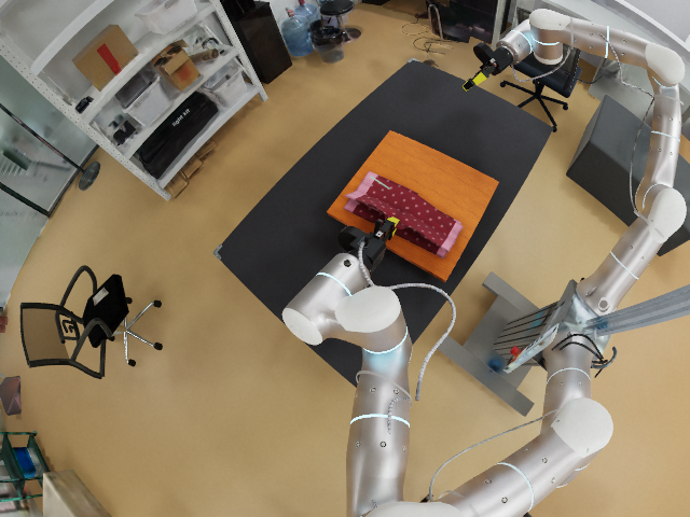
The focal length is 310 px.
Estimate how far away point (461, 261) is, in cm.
85.2
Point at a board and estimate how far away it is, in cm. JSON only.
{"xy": [417, 170], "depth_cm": 88.6}
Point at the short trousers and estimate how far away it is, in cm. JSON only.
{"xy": [430, 227], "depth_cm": 80.6}
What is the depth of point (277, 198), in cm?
102.9
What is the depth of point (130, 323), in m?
1.716
